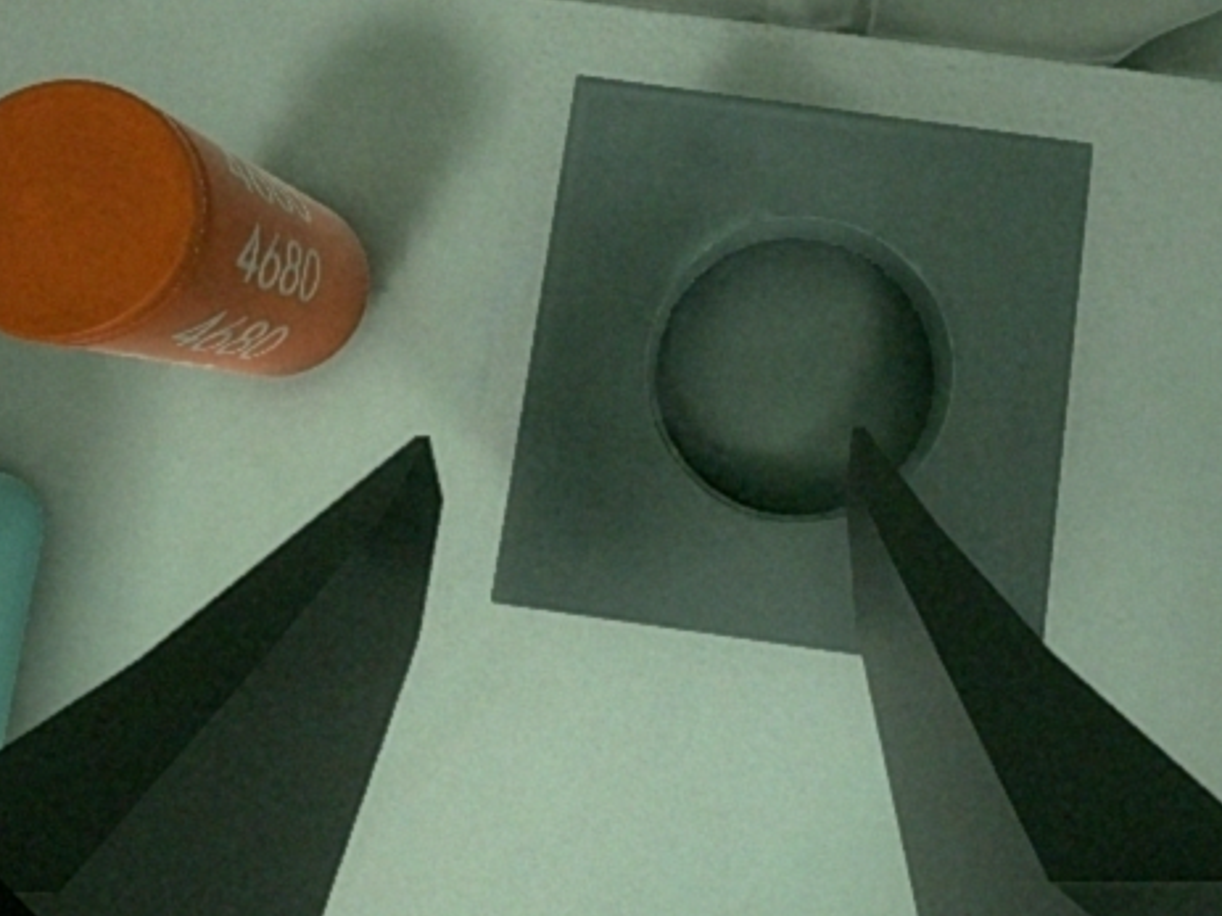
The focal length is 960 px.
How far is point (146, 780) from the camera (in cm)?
6.6
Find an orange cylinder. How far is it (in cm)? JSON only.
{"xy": [143, 228], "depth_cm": 16.4}
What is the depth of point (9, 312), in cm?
16.2
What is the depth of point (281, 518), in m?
0.237
